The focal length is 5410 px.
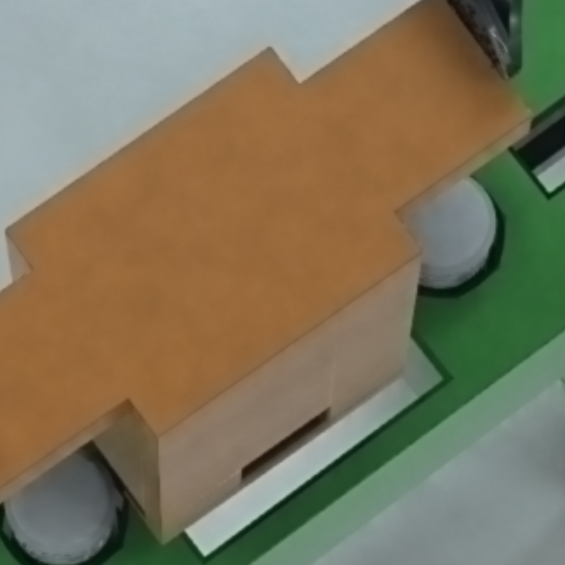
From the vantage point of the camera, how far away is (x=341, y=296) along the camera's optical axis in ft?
2.152

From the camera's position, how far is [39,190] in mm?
846

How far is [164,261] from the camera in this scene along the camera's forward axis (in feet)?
2.154

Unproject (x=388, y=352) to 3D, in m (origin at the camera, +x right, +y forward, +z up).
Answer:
(0.014, 0.701, -0.009)

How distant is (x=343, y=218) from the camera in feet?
2.159

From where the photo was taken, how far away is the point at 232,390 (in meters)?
0.655

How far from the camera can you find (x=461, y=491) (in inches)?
32.84

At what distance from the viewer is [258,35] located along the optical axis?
852 millimetres

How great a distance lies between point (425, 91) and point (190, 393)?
4.8 cm

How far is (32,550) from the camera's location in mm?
725

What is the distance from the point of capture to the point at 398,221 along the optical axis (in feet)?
2.159

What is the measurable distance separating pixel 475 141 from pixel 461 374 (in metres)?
0.079

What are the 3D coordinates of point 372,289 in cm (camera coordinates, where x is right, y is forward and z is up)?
(1.1, 65.7, -0.1)

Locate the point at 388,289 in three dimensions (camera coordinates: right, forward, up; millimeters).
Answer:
(13, 664, -1)
